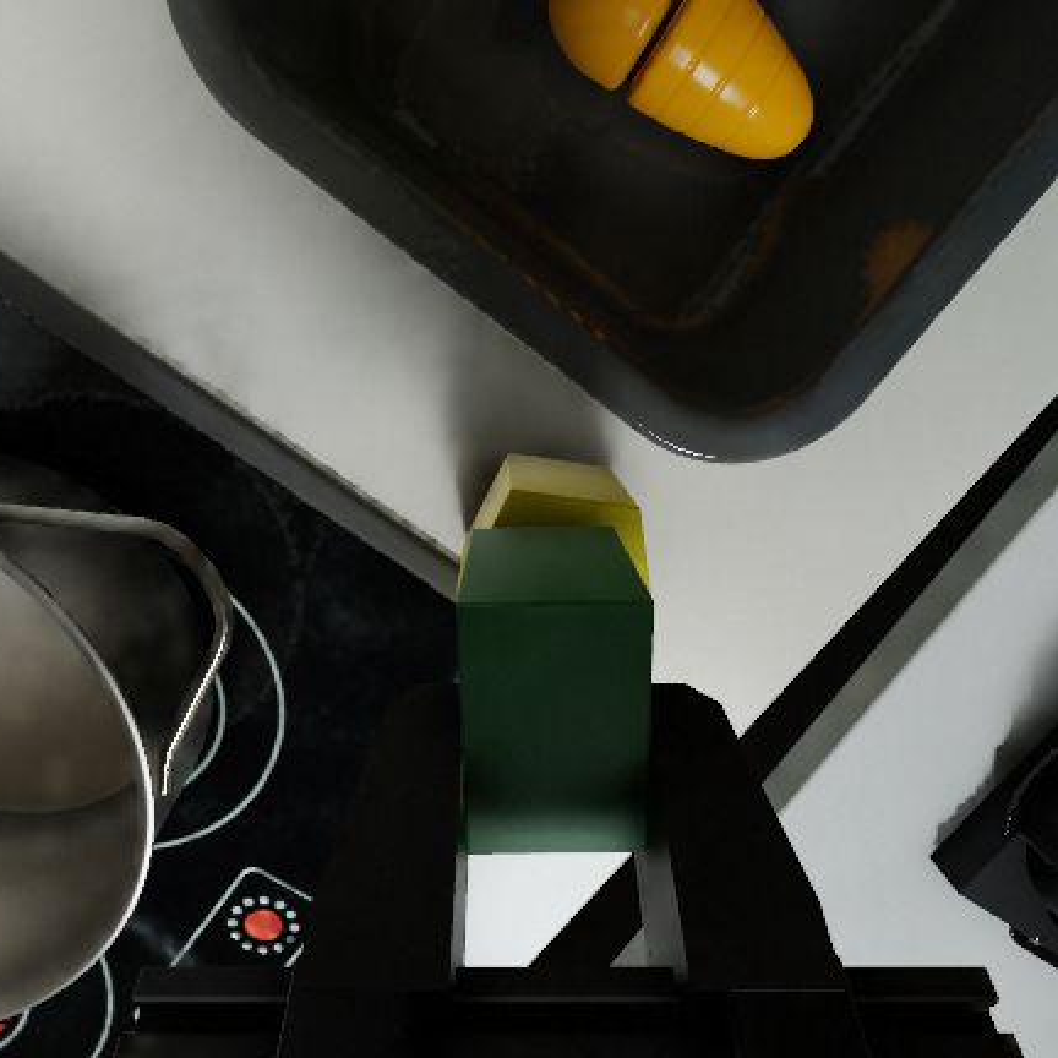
**Question:** Let's figure out how wide the green block seen at (537, 682) is.
**Answer:** 2.6 centimeters.

**Question:** How long is the green block seen at (537, 682), measured along its longest visible side?
**Answer:** 5.0 centimeters.

